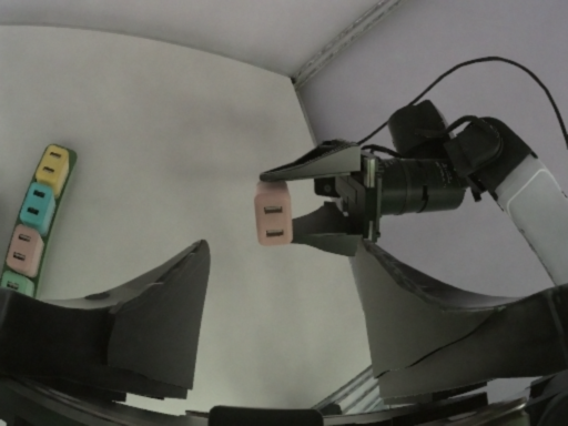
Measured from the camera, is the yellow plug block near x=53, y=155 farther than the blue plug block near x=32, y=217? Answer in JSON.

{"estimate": true}

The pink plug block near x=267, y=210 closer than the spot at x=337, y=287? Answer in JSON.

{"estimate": true}

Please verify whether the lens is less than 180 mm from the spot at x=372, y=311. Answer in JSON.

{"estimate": true}

